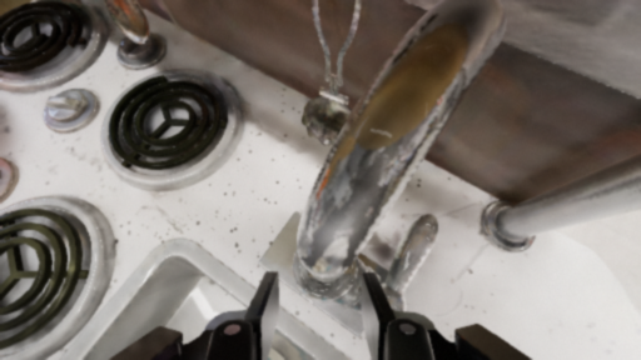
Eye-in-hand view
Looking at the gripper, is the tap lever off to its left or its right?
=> right
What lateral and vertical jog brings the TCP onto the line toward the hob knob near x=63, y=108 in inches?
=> 9.9 inches to the left, 4.1 inches up
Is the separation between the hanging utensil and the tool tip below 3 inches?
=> no
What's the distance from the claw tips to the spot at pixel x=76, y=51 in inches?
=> 14.9 inches
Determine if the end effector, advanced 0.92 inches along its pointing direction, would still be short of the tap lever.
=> yes
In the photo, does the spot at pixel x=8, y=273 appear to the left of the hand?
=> yes
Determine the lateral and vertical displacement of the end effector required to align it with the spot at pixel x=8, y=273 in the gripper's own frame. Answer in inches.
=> 9.8 inches to the left, 1.3 inches down
